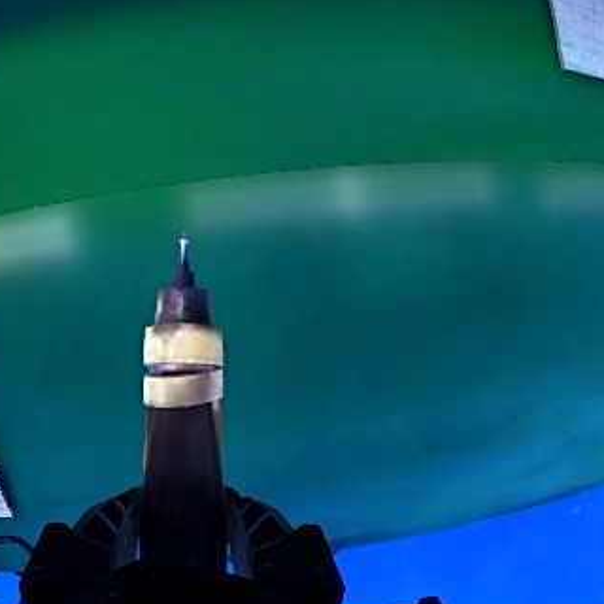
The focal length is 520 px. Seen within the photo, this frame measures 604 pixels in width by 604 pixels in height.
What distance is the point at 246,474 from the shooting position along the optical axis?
0.324 meters

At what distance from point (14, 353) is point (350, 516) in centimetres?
25.0

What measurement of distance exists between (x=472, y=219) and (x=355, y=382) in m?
0.123

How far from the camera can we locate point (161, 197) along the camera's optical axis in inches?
10.79

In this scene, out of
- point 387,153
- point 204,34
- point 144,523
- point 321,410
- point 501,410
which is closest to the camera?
point 144,523

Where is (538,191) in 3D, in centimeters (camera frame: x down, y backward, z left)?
(-7.2, -31.5, -15.6)

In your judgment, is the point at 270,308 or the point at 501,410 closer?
the point at 270,308

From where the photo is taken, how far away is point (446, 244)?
0.311 meters

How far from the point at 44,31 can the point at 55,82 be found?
0.032m

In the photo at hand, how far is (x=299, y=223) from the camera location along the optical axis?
0.292 meters

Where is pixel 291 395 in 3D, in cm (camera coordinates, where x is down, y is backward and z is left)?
(5.7, -31.6, 0.6)

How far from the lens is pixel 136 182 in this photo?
0.272m

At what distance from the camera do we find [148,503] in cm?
17.2

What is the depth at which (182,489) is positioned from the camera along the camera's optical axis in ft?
0.565

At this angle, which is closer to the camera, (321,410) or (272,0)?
(272,0)

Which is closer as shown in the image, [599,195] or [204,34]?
[204,34]

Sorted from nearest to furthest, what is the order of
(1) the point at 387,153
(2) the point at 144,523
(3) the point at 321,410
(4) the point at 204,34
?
(2) the point at 144,523, (4) the point at 204,34, (1) the point at 387,153, (3) the point at 321,410

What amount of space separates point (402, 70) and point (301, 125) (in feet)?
0.234

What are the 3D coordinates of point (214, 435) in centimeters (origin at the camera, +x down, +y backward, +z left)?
(4.9, -18.5, 3.2)

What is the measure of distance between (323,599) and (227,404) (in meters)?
0.197

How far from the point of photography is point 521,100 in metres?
0.303

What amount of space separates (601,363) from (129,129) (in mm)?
361

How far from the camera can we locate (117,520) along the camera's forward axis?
166 mm
